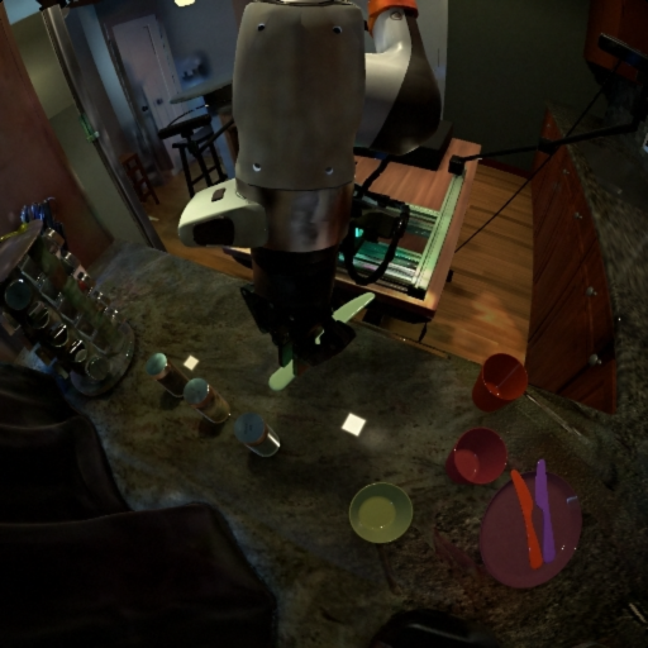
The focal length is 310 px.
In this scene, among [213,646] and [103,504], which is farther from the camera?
[103,504]

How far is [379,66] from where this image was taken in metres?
0.194

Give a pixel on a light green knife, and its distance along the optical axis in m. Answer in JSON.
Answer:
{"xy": [346, 315], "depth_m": 0.390}

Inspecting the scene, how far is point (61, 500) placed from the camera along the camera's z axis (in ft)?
1.051

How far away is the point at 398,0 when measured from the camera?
0.577 feet

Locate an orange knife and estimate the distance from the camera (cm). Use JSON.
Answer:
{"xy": [527, 498], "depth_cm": 34.7}

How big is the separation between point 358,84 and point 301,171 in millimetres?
66

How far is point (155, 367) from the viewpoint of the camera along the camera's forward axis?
0.461 meters

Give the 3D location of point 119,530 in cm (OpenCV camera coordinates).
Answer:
(-25.4, 25.7, 27.2)

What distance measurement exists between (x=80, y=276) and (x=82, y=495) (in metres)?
0.399

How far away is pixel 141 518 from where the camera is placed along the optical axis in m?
0.319

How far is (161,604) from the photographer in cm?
20.7

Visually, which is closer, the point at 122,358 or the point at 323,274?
the point at 323,274

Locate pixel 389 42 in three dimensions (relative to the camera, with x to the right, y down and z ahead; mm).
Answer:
(60, -260, 203)

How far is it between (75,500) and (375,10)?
2.542 feet

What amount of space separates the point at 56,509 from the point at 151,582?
0.733ft

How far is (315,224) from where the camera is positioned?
0.658ft

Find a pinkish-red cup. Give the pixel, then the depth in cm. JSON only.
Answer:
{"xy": [471, 452], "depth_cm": 41.9}

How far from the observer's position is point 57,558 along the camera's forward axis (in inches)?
6.44

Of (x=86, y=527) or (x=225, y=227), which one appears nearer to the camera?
(x=225, y=227)

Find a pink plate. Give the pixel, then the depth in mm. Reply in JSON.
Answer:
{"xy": [495, 528], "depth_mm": 346}
